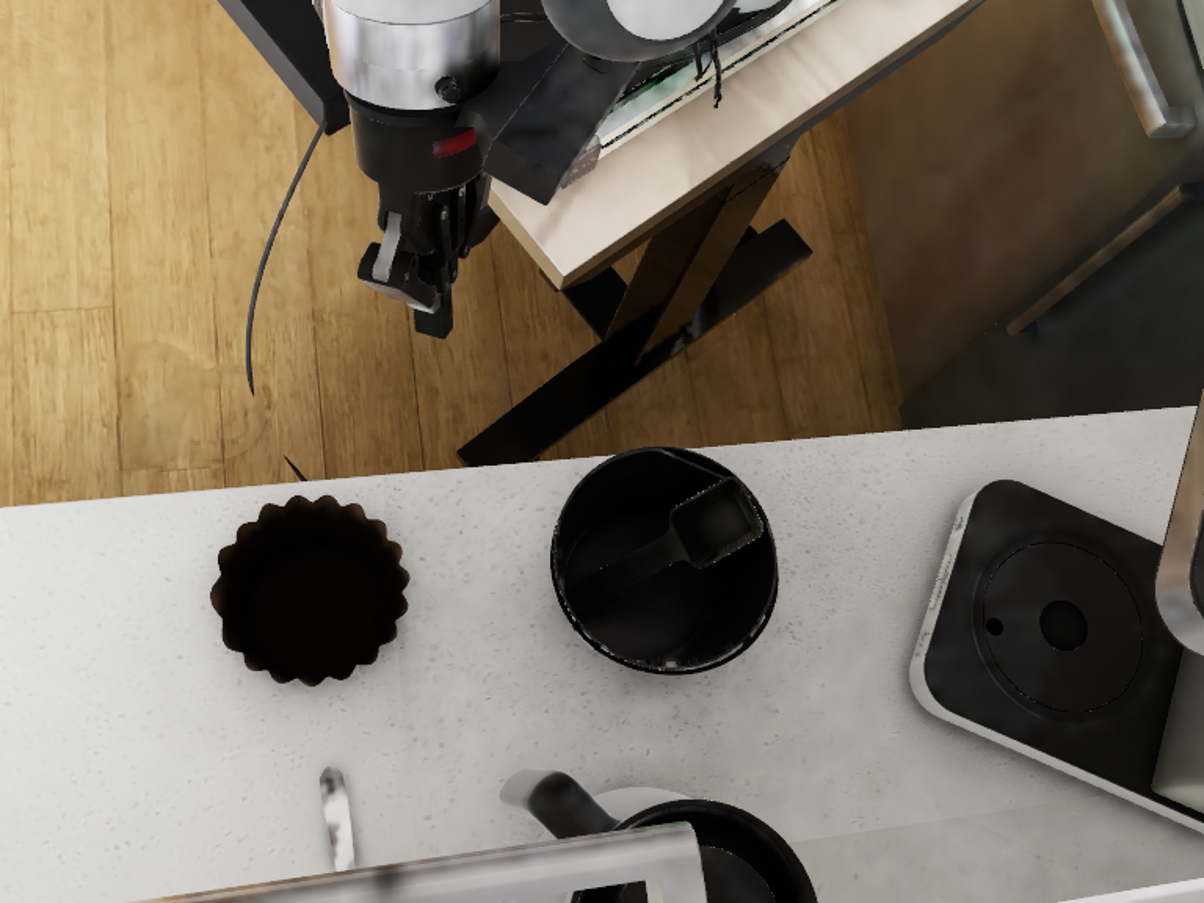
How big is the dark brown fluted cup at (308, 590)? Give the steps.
Physical size: about 11.3 cm
Edges: (219, 615), (399, 565)
Apparent size = sqrt((399 - 219)^2 + (615 - 565)^2) = 187 px
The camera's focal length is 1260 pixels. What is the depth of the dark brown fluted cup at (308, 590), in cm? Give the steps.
Depth = focal length * physical size / apparent size = 1260 * 11.3 / 187 = 76.1 cm
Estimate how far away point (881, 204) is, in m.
1.85
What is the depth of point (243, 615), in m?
0.81
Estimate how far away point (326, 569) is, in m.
0.83
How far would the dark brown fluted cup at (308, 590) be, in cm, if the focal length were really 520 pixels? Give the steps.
Depth = focal length * physical size / apparent size = 520 * 11.3 / 187 = 31.4 cm
